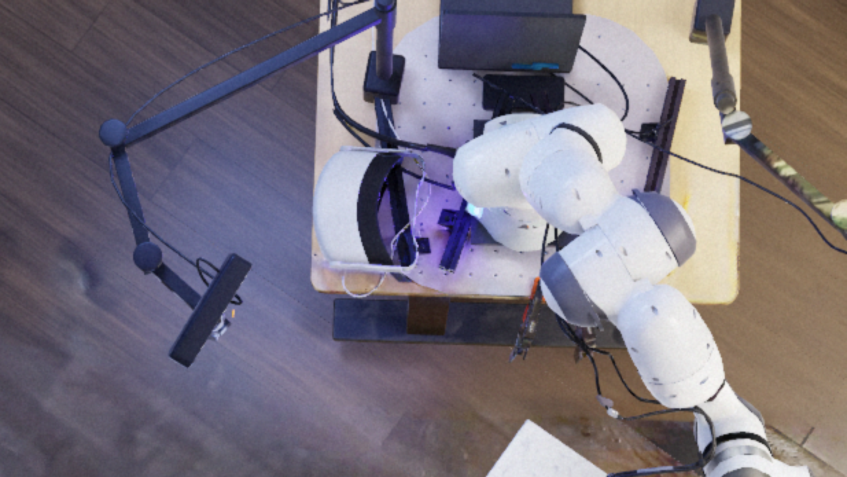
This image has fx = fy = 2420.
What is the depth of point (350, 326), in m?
4.535
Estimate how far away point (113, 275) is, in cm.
465.8
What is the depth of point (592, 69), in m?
3.908
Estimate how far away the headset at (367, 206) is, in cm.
390.8
